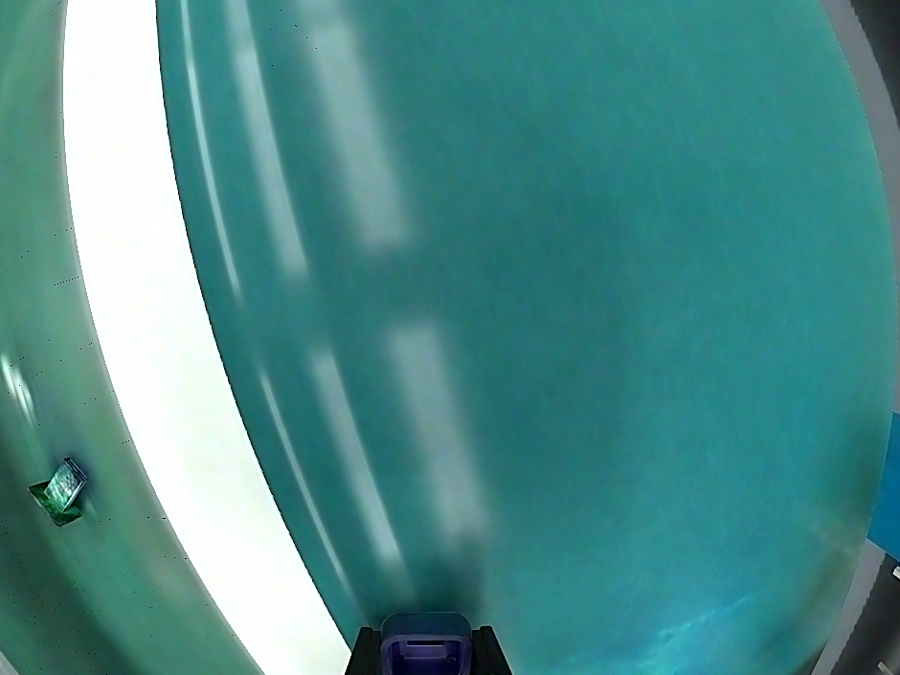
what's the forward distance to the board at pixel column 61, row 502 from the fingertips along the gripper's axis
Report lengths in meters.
0.005 m
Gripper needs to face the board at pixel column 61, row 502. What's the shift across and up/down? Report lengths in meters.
Left by 0.153 m / up by 0.042 m
